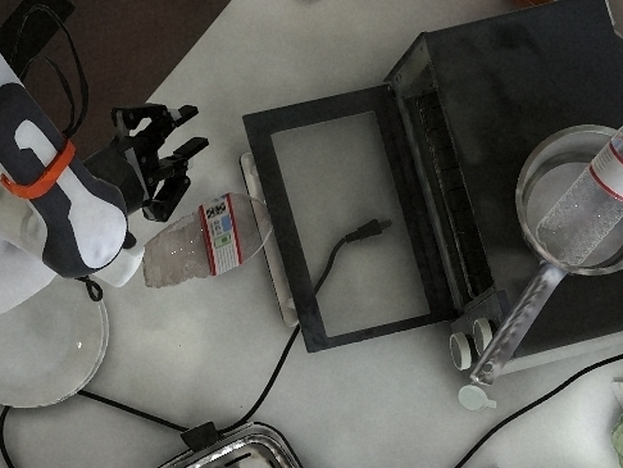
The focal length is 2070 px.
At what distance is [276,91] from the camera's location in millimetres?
2387

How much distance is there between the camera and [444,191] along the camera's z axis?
229.2 centimetres

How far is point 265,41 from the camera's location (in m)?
2.40

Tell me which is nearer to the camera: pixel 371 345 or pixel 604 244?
pixel 604 244

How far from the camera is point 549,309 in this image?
7.073 feet

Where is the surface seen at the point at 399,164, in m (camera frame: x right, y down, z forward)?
(0.099, -0.078, 2.351)

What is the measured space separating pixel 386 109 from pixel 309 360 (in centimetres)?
29.9

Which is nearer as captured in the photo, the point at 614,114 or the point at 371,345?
the point at 614,114

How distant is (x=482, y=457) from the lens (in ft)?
7.64

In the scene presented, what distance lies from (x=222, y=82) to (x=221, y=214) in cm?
17.0

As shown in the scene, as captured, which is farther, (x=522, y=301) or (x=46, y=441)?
(x=46, y=441)

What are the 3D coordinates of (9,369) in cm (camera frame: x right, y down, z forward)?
(-33.5, 15.1, 230.0)

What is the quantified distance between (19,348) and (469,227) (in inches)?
20.59

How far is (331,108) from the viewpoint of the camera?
234.6cm

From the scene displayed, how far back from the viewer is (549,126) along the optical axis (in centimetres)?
219.0

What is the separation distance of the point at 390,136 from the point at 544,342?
34.0cm

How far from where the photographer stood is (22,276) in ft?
6.66
